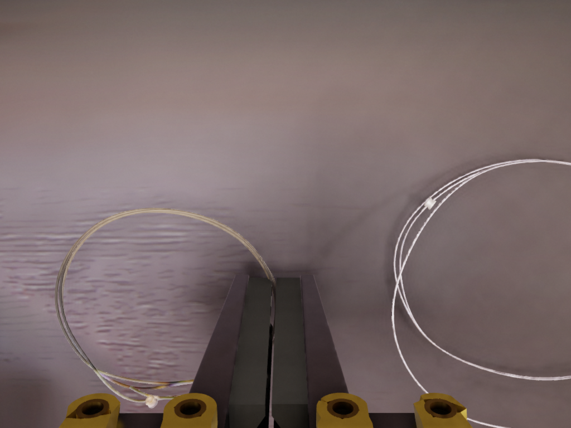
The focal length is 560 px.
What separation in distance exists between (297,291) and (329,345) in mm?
35

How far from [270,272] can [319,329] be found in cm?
3.7

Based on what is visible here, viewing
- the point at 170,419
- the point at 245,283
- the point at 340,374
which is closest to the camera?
the point at 170,419

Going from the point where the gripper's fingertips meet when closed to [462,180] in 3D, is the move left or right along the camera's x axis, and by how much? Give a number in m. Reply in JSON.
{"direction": "right", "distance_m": 0.061}

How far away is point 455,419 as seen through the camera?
0.10 meters

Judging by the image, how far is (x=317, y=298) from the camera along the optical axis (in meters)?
0.16

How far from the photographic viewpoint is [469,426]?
0.10 meters

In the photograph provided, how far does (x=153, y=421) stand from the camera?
110 millimetres

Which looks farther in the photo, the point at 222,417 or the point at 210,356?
the point at 210,356

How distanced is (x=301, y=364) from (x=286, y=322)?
2.1 centimetres

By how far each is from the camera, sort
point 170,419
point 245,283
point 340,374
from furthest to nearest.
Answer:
point 245,283 → point 340,374 → point 170,419

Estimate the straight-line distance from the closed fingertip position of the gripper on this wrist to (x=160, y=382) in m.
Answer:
0.05

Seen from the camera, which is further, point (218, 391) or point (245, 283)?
point (245, 283)

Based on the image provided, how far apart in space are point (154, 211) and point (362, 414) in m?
0.10

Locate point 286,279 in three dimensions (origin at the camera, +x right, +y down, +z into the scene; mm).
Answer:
(0, 21, 180)

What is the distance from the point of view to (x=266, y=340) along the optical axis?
0.465 feet

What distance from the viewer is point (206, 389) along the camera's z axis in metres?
0.12

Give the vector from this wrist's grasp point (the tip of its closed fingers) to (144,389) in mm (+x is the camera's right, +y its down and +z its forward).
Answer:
(-44, 28, 8)

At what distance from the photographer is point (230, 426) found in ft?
0.39

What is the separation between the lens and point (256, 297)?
167 millimetres

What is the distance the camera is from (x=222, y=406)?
11.4cm

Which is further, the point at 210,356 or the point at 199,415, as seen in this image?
the point at 210,356

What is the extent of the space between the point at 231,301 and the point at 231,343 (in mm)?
24

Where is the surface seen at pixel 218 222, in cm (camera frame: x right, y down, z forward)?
(-2.1, 0.3, 17.4)

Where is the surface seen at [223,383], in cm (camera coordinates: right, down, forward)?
(-1.3, 3.7, 12.2)

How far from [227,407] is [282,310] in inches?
1.85

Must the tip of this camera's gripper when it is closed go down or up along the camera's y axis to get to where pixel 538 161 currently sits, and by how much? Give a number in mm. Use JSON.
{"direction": "up", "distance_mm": 48}
